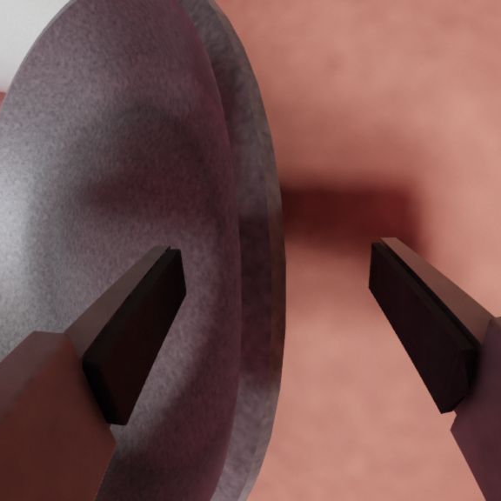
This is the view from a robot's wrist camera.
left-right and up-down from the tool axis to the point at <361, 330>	32 millimeters to the right, 36 millimeters down
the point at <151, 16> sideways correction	53 millimeters to the left
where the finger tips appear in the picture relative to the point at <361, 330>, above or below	above
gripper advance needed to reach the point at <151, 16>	66 millimeters
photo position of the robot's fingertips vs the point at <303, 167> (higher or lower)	lower
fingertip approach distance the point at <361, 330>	26 millimeters
